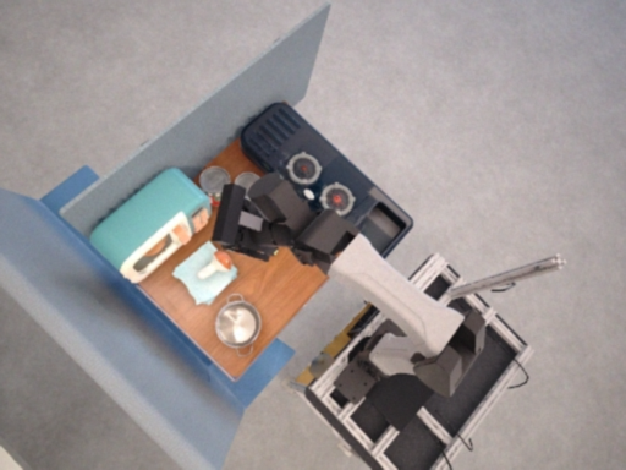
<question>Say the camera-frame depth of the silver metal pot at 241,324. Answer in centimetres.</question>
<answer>98.8</answer>
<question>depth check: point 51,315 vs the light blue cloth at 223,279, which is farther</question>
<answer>light blue cloth at 223,279</answer>
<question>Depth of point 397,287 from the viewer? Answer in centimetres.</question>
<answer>58.5</answer>
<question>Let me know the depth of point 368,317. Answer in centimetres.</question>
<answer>143.2</answer>
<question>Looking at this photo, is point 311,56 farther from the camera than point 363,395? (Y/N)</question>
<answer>Y</answer>
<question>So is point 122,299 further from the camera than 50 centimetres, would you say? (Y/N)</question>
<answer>Y</answer>
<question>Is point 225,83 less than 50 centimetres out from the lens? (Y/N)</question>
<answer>N</answer>
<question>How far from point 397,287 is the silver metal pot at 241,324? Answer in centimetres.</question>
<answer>50.4</answer>
